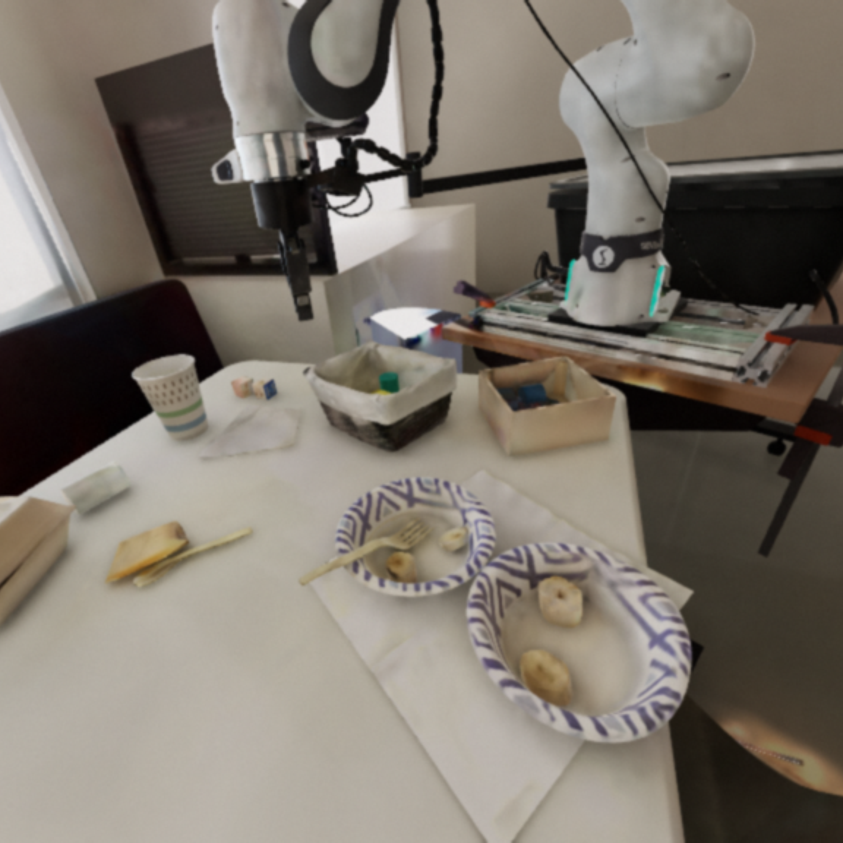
The breadth of the wooden box @ (x=565, y=419) is about 0.168 meters.
The real-world distance between the white patterned paper cup @ (x=163, y=392) and the lined basket @ (x=368, y=419) is approximately 0.306 meters.
